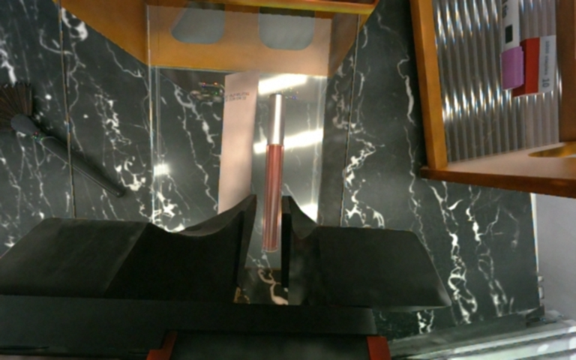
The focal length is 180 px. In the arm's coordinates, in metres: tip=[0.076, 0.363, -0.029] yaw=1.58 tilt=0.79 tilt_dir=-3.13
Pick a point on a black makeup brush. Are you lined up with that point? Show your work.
Black makeup brush: at (19, 121)
Spot straight below the gripper: (272, 189)
Error right in the picture ~ -0.314 m
Error up in the picture ~ 0.050 m
Picture right, in the arm's axes = (cos(yaw), sin(yaw)) = (cos(1.58), sin(1.58)) = (-0.009, 1.000)
Picture up, in the arm's axes = (-sin(yaw), cos(yaw)) = (-1.000, -0.009)
Move = error right * picture right + error up * picture up = -0.314 * (-0.009, 1.000) + 0.050 * (-1.000, -0.009) = (-0.047, -0.314) m
New position = tip + move = (0.076, 0.363) + (-0.047, -0.314) = (0.029, 0.049) m
Length of the move = sqrt((-0.047)**2 + (-0.314)**2) = 0.317 m
Lined up (within 0.02 m)? 0.317 >= 0.02, so no
